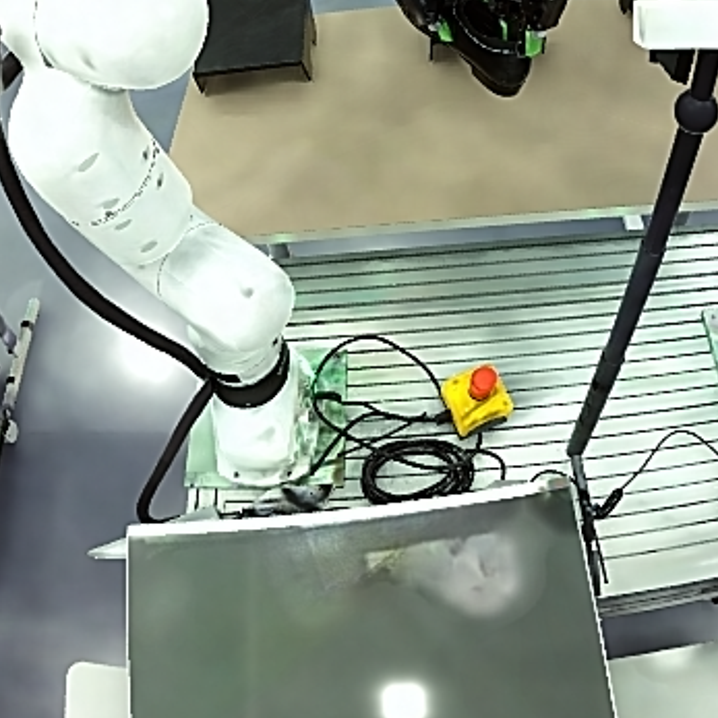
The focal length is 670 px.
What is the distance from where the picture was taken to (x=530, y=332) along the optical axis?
1.038 meters

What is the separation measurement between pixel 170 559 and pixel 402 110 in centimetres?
82.0

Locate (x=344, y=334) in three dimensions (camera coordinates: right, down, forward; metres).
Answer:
(-0.023, -0.040, 1.085)

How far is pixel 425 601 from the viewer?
0.816m

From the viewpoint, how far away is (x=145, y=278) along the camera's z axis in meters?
0.709

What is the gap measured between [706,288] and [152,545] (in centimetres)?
95.6

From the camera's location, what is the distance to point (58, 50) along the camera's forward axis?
430 millimetres

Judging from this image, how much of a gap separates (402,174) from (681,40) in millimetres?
735

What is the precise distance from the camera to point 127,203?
53.8 centimetres

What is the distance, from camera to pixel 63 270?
0.597 meters

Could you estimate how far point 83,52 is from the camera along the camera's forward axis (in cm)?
41.7

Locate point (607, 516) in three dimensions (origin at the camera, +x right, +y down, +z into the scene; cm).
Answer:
(34.0, 22.7, 88.2)

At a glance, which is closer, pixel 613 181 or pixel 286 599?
pixel 286 599

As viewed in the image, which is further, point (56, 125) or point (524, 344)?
point (524, 344)

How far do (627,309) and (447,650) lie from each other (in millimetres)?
479

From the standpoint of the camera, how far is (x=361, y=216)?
3.332ft

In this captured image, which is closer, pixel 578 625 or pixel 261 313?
pixel 261 313
